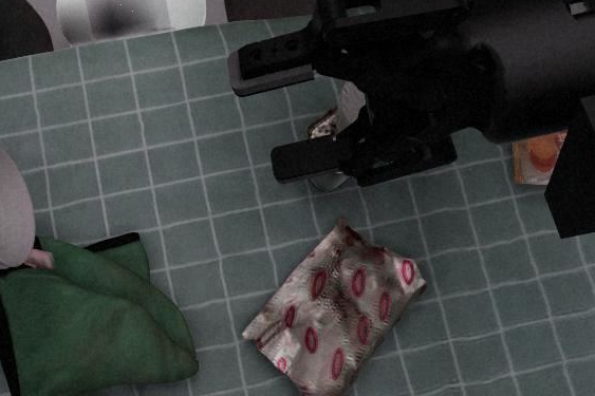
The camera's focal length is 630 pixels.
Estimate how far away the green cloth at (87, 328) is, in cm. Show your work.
Actual size ≈ 11.8 cm
Edge pixels: (75, 246), (96, 390)
Size in pixels = √((96 − 75)² + (390 − 246)²) = 146 px
Depth = focal length × actual size / size in pixels = 630 × 11.8 / 146 = 50.9 cm
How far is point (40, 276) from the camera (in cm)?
50.4
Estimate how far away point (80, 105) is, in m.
0.62
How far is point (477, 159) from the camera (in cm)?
61.1
